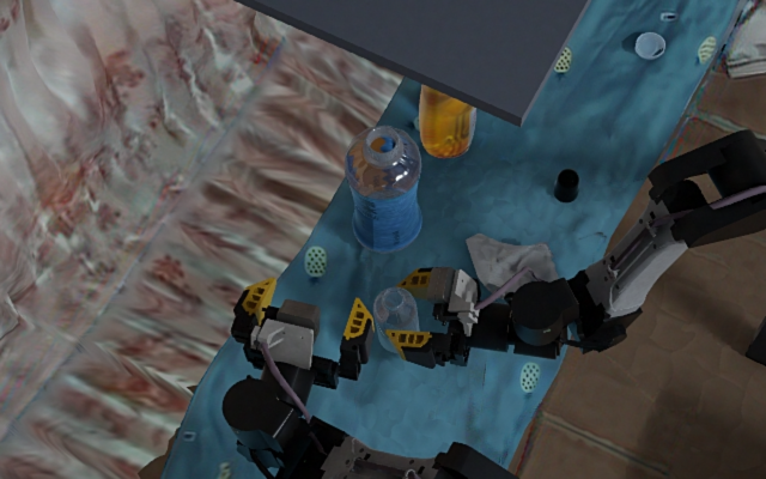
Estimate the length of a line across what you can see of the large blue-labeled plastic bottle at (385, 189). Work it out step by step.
Actual span ≈ 7.9 cm
Opposite edges: (351, 190), (417, 189)
Span in the image = √((417 - 351)² + (190 - 189)²) = 66 px
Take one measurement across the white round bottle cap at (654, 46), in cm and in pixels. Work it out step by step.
Actual span ≈ 4.0 cm
Opposite edges: (635, 46), (665, 46)
Span in the image = 665 - 635 = 30 px
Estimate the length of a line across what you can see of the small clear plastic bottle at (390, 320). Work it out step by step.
Actual span ≈ 5.0 cm
Opposite edges: (375, 323), (417, 316)
Span in the image = √((417 - 375)² + (323 - 316)²) = 43 px
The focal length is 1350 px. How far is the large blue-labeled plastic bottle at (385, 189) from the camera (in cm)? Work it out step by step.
Depth = focal length × actual span / span in the image = 1350 × 7.9 / 66 = 161.6 cm
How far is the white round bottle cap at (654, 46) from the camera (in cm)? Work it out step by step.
Depth = focal length × actual span / span in the image = 1350 × 4.0 / 30 = 180.0 cm
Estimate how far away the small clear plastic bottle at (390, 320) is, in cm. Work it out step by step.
Depth = focal length × actual span / span in the image = 1350 × 5.0 / 43 = 157.0 cm
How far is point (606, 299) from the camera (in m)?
1.509
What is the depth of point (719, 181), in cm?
140.0
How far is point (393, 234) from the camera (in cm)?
166.3
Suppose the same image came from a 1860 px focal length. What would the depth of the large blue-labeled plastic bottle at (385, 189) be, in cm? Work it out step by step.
Depth = focal length × actual span / span in the image = 1860 × 7.9 / 66 = 222.6 cm
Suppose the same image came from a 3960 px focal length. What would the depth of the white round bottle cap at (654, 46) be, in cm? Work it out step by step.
Depth = focal length × actual span / span in the image = 3960 × 4.0 / 30 = 528.0 cm
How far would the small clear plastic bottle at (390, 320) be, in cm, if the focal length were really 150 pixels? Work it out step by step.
Depth = focal length × actual span / span in the image = 150 × 5.0 / 43 = 17.4 cm
